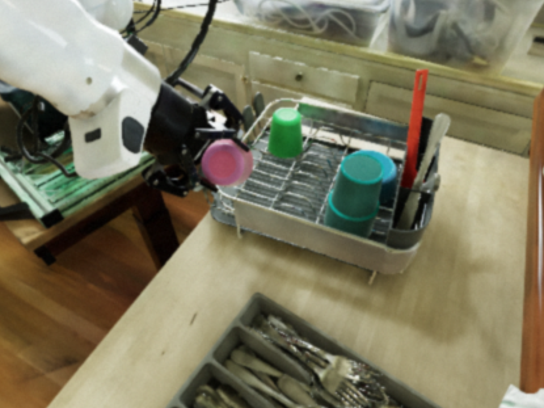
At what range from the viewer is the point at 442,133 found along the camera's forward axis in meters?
0.572

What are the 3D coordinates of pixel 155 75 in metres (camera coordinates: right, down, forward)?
(-0.112, -0.123, 0.347)

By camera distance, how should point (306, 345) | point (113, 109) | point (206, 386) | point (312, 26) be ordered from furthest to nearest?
point (312, 26)
point (306, 345)
point (206, 386)
point (113, 109)

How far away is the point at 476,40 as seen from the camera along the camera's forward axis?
106.0 centimetres

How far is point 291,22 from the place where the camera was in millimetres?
1290

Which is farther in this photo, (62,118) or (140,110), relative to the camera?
(62,118)

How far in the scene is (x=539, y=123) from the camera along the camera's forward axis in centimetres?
70.2

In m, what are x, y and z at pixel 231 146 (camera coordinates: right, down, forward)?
(-0.054, -0.077, 0.485)

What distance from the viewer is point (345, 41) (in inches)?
49.27

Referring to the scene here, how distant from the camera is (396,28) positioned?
1.152 meters

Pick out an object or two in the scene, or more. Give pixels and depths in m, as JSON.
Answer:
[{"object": "teal cup", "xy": [361, 188], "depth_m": 0.541}, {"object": "dish rack", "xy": [354, 122], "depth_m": 0.783}, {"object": "translucent box", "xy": [454, 26], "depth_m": 1.063}]

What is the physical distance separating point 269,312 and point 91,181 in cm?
55.2

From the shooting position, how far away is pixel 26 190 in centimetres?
84.1

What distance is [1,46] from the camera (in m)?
0.252

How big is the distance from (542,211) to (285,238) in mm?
391

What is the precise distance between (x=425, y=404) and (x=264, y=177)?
484 millimetres

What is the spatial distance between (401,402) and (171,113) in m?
0.482

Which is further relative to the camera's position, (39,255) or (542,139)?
(39,255)
